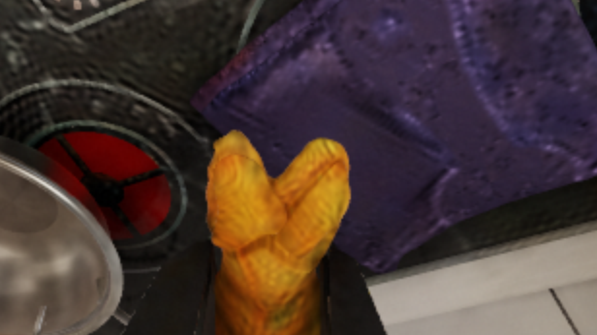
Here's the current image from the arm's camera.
depth from camera for the orange toy located at [254, 277]
[m] Tell me briefly.
About 0.095 m.
depth from camera for the purple folded cloth located at [425, 47]
[m] Tell me briefly.
About 0.127 m.
depth from camera for the spot at [16, 57]
[m] Tell me briefly.
About 0.135 m.
